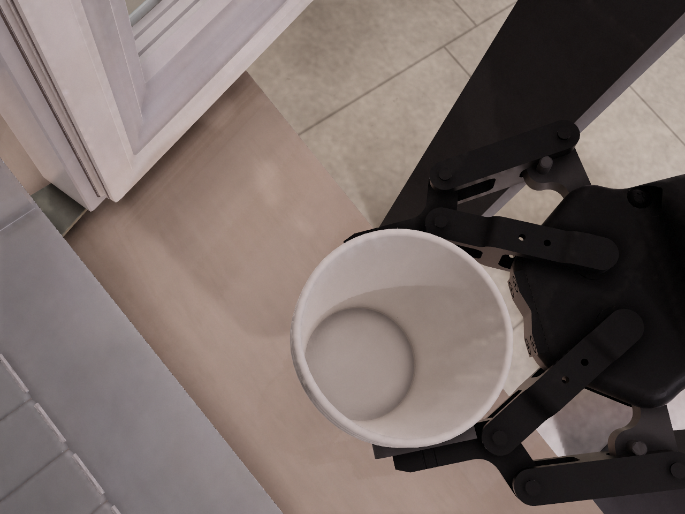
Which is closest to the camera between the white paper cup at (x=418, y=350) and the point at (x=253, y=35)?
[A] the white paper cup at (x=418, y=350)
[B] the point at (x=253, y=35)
[A] the white paper cup at (x=418, y=350)
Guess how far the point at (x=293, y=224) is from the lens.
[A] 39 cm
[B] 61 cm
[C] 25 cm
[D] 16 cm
[A] 39 cm
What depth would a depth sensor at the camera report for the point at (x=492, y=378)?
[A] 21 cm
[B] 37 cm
[A] 21 cm
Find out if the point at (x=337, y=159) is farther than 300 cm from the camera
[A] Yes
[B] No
[B] No
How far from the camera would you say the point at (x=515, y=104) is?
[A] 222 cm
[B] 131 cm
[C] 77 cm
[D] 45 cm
[C] 77 cm
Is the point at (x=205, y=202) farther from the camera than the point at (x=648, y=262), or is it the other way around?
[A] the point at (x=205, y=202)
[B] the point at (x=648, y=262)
[A] the point at (x=205, y=202)
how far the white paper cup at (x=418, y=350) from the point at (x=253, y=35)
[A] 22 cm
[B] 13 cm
[A] 22 cm
